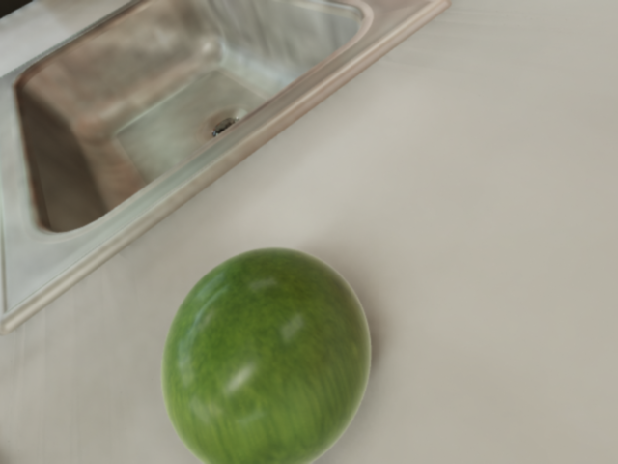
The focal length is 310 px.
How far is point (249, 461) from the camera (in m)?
0.066
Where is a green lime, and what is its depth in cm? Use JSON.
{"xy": [303, 352], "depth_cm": 6.7}
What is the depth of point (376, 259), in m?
0.133
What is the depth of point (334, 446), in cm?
10.0
